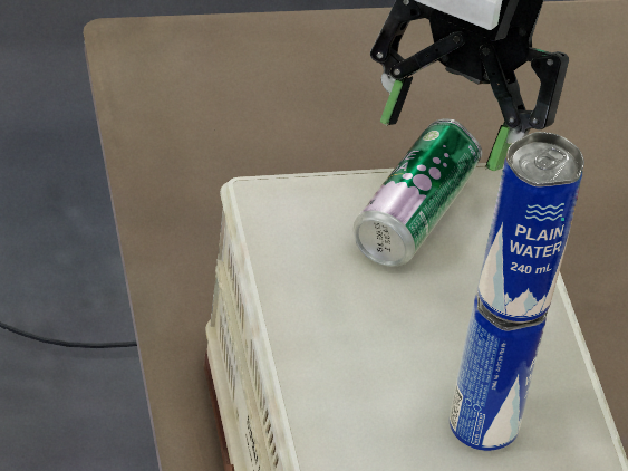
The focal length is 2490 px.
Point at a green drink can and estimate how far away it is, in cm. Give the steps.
Pixel: (397, 210)
Endpoints: (390, 173), (444, 213)
Size in pixels = sqrt((444 - 390)^2 + (213 - 173)^2) = 67 px
Real size ≈ 5.2 cm
Distance = focal length * real size / size in pixels = 2490 * 5.2 / 67 = 193.3 cm
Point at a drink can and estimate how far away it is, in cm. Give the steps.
Pixel: (505, 364)
Endpoints: (459, 366), (530, 383)
Size in pixels = sqrt((530 - 459)^2 + (383 - 366)^2) = 73 px
Real size ≈ 5.2 cm
Distance = focal length * real size / size in pixels = 2490 * 5.2 / 73 = 177.4 cm
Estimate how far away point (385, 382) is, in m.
1.848
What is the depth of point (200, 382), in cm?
211.3
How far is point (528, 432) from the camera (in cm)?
182.9
